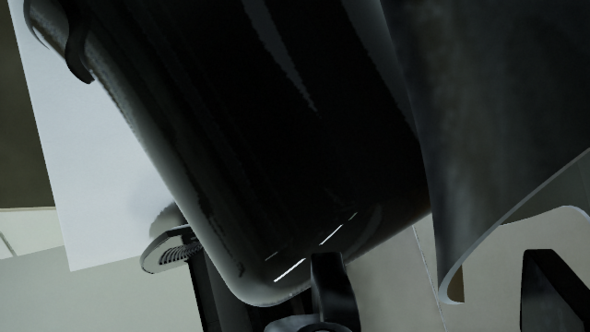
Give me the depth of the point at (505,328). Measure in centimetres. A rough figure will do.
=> 51 centimetres
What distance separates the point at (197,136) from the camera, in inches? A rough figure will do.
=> 11 inches
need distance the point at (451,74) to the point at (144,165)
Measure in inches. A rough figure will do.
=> 20 inches
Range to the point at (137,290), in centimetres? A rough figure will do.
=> 156 centimetres
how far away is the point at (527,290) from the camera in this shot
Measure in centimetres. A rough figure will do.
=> 16 centimetres
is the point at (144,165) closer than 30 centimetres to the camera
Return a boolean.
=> false
